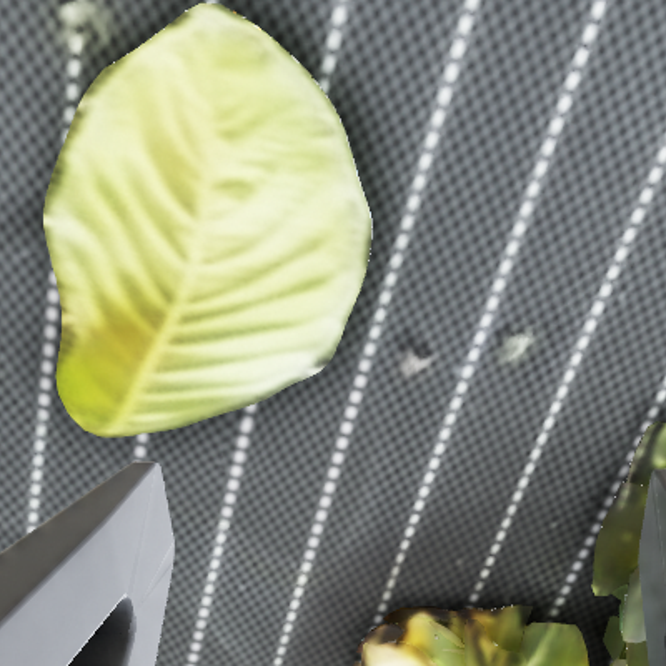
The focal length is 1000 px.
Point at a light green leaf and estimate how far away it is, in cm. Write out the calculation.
Pixel: (178, 275)
Edge pixels: (45, 229), (366, 202)
Size in pixels = √((366 − 45)² + (229 − 202)²) = 322 px
True size ≈ 5.8 cm
Distance = focal length × true size / size in pixels = 1000 × 5.8 / 322 = 18.0 cm
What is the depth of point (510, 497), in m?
0.22
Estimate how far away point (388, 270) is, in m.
0.19
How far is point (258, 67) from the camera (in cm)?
16.2
